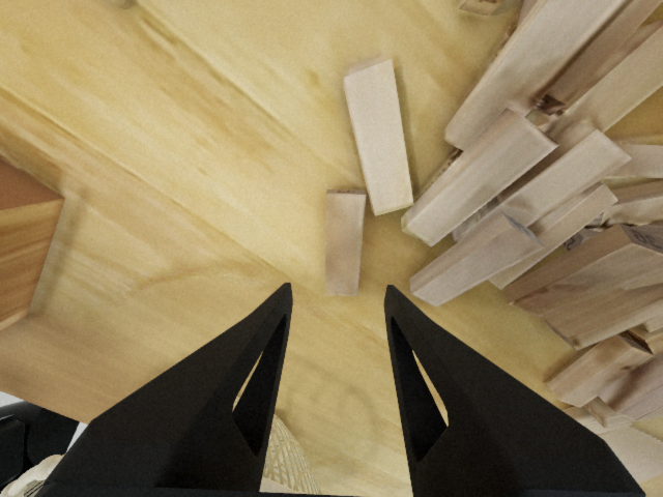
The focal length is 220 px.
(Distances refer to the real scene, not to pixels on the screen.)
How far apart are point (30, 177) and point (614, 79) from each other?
1.003ft

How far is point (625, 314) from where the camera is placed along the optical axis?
13.6 cm

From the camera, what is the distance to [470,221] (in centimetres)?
12.1

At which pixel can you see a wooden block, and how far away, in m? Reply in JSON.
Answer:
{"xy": [578, 273], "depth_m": 0.111}

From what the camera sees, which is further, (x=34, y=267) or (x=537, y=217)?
(x=34, y=267)

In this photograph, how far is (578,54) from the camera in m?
0.077

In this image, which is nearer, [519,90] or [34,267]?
[519,90]

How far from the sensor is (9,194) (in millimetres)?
119

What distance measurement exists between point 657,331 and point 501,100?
20.0 centimetres

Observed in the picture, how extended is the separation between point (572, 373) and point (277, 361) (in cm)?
23.9

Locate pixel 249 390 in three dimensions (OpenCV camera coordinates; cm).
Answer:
(-3.2, 5.5, 8.6)

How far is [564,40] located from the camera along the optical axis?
0.076 meters

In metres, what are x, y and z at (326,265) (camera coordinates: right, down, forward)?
(-0.003, 0.010, 0.136)

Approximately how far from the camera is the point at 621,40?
0.277 ft

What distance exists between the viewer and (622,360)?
0.523ft

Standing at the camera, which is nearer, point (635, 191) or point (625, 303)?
point (635, 191)

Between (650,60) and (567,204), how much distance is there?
0.060 m

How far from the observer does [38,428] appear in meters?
0.320
